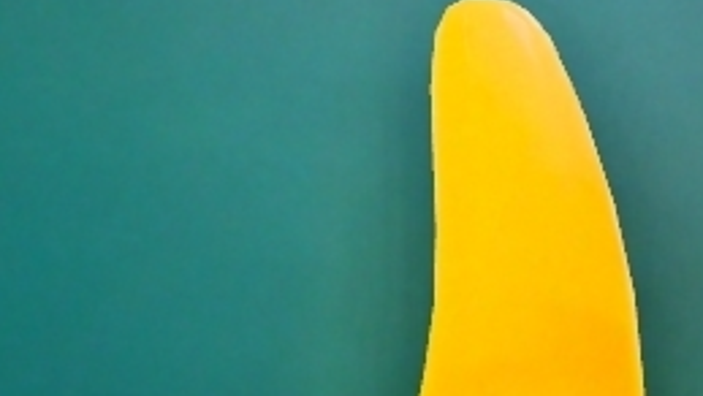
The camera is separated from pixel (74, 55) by 0.138 m.
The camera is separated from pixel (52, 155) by 0.132 m.
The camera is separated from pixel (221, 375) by 0.119 m.
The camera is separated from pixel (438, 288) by 0.106 m.
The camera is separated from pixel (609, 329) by 0.100 m.
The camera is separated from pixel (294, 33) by 0.139 m.
